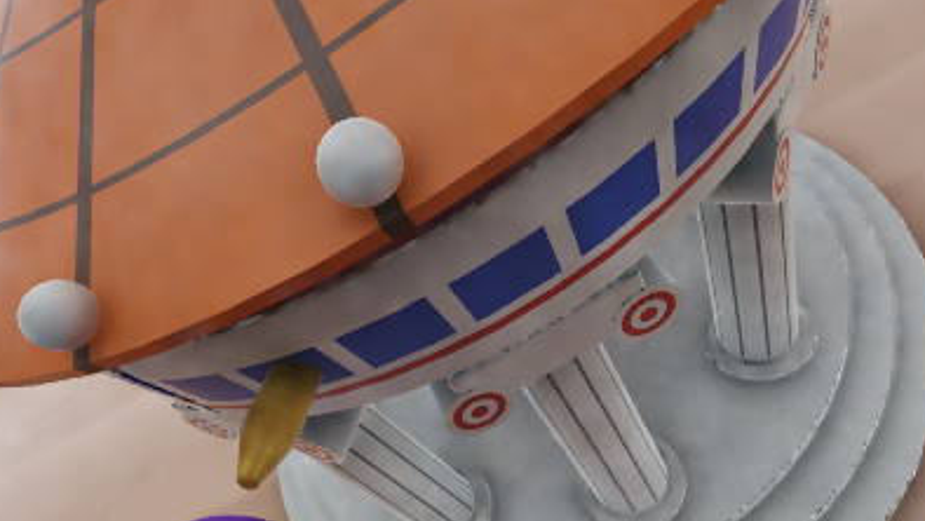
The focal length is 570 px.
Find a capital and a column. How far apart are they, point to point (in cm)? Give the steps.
Capital: at (463, 407), depth: about 8.9 cm
Column: at (574, 397), depth: about 10.2 cm
Gap in the image plane: about 2.0 cm
Depth gap = 10.2 - 8.9 = 1.3 cm
Total distance = sqrt(gap in the image plane^2 + depth gap^2) = sqrt(2.0^2 + 1.3^2) = 2.4 cm
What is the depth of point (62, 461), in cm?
32.2
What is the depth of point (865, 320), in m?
0.156
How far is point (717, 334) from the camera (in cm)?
15.9
